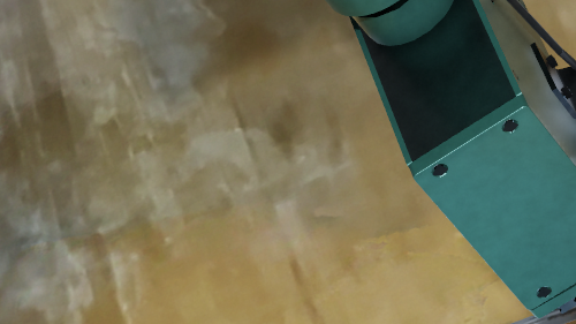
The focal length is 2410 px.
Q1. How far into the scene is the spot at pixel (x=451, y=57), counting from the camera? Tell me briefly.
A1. 79.1 cm or so.

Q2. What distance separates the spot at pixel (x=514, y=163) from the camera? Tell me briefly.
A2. That's 77.3 cm.

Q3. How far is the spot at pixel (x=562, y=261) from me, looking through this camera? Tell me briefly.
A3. About 80.6 cm from the camera.

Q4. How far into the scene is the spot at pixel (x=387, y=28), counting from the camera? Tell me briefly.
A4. Roughly 80.3 cm.

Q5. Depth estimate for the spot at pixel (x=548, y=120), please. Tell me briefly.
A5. 78.5 cm, roughly.

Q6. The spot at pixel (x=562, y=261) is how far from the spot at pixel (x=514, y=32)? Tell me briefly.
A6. It's about 8.5 cm.

